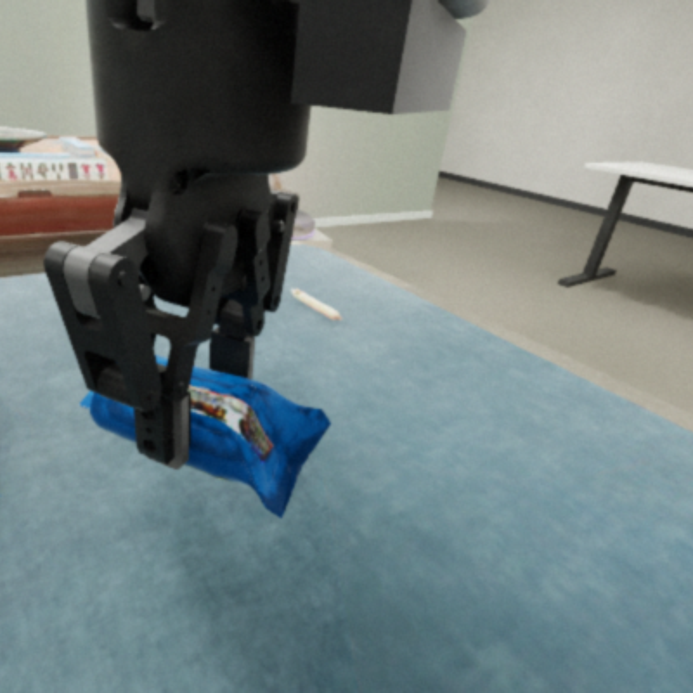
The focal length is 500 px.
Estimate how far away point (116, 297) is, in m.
0.144
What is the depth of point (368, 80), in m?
0.112
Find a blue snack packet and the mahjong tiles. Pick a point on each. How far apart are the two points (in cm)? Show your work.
Blue snack packet: pixel (264, 449), depth ≈ 21.7 cm
Mahjong tiles: pixel (12, 172), depth ≈ 114.3 cm
Offset across the image ≈ 74.4 cm
Depth offset = 114.3 - 21.7 = 92.6 cm
Distance = √(offset across the image² + depth offset²) = √(74.4² + 92.6²) = 118.8 cm
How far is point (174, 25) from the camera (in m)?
0.135
